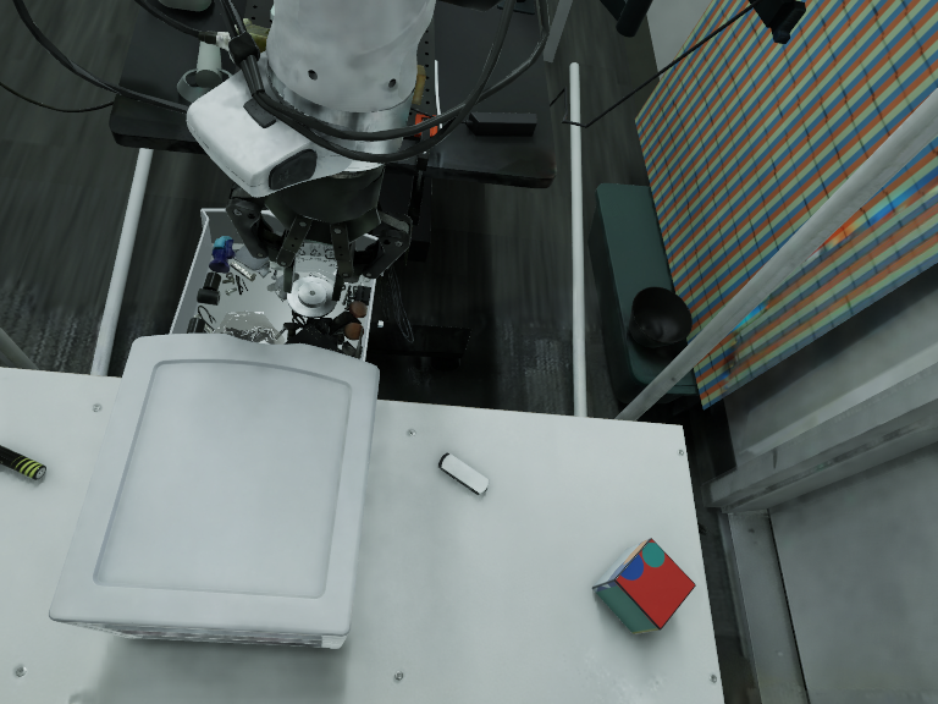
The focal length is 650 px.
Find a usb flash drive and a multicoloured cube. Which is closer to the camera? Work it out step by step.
Usb flash drive: pixel (469, 476), depth ≈ 65.2 cm
Multicoloured cube: pixel (634, 599), depth ≈ 58.1 cm
Depths: 58.1 < 65.2
Closer: multicoloured cube
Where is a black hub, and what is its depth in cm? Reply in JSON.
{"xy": [506, 124], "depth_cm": 93.3}
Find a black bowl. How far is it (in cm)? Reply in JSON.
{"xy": [654, 312], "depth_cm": 159.5}
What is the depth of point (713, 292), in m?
1.49
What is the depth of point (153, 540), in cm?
41.9
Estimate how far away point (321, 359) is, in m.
0.49
